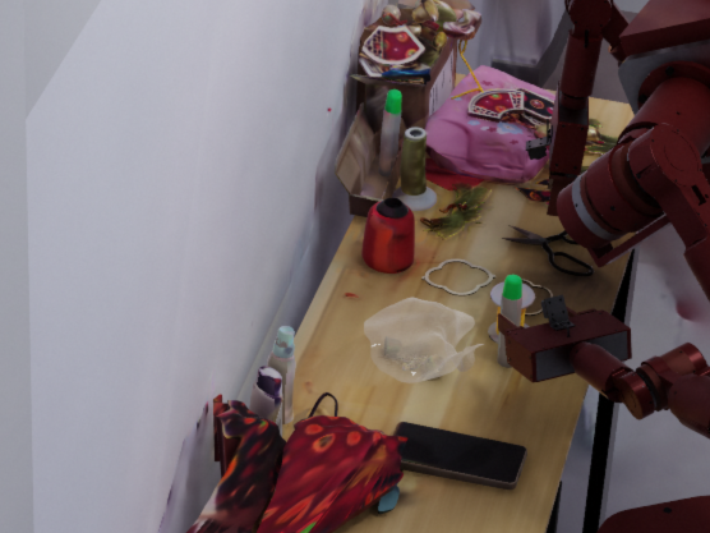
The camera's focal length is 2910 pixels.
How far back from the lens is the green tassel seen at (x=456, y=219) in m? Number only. 4.16
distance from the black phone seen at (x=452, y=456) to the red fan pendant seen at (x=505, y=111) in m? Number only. 0.73
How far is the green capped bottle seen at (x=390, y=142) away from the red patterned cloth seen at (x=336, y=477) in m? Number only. 0.76
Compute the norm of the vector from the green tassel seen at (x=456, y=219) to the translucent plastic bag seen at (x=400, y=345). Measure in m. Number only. 0.38
